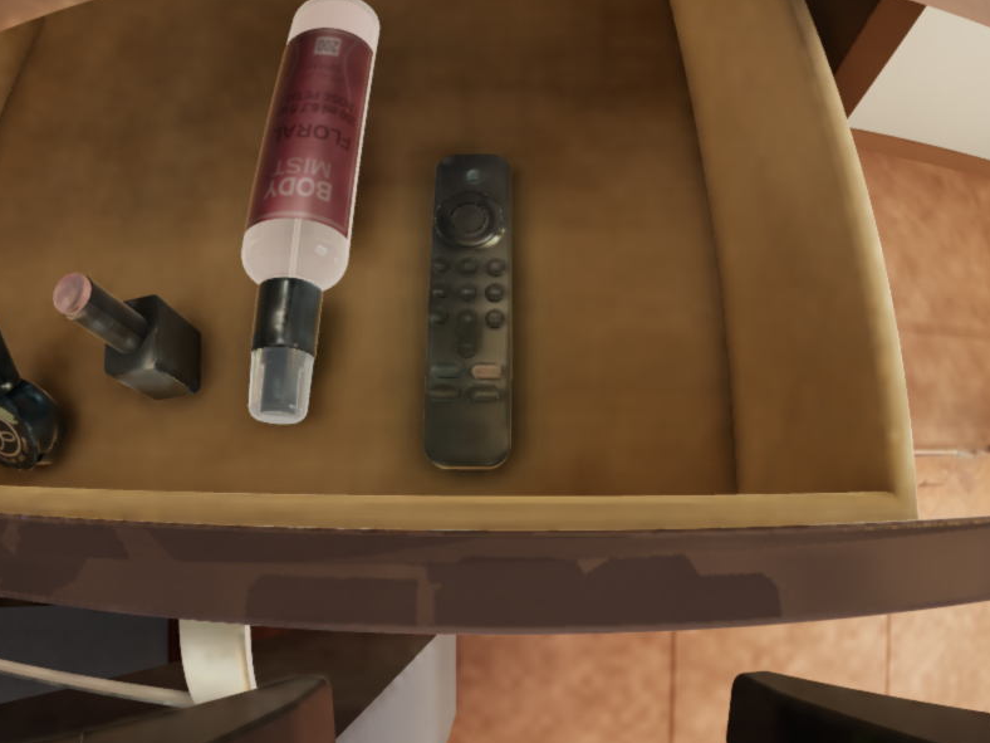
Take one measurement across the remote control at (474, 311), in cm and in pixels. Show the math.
Actual size ≈ 3.4 cm
Opposite edges: (428, 311), (511, 311)
Apparent size = 511 - 428 = 83 px
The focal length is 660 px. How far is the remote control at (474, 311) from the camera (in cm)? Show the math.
Depth = focal length * actual size / apparent size = 660 * 3.4 / 83 = 27.0 cm
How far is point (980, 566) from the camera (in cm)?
10.7
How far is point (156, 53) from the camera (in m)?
0.318
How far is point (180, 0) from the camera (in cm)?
32.8
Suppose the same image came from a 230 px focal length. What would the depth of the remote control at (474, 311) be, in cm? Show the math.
Depth = focal length * actual size / apparent size = 230 * 3.4 / 83 = 9.4 cm
